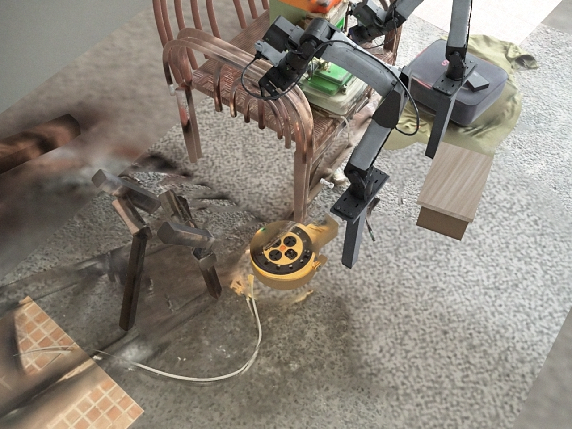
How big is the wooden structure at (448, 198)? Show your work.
Actual size: about 32.3 cm
Edges: (437, 232), (466, 149)
Size in pixels = sqrt((466 - 437)^2 + (232 - 149)^2) = 88 px
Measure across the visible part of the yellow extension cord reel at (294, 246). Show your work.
Actual size: about 23.2 cm
Edges: (290, 220), (301, 285)
Size in pixels = sqrt((301 - 290)^2 + (285 - 220)^2) = 66 px
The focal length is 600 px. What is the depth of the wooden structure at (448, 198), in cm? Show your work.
Depth = focal length * actual size / size in pixels = 600 * 32.3 / 88 = 220.2 cm
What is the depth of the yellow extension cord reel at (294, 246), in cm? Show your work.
Depth = focal length * actual size / size in pixels = 600 * 23.2 / 66 = 210.9 cm
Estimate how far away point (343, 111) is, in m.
1.96
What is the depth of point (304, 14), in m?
1.79
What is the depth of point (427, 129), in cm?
245.6
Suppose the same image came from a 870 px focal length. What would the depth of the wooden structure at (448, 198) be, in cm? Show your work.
Depth = focal length * actual size / size in pixels = 870 * 32.3 / 88 = 319.3 cm
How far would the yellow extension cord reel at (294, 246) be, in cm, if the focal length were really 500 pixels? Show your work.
Depth = focal length * actual size / size in pixels = 500 * 23.2 / 66 = 175.8 cm
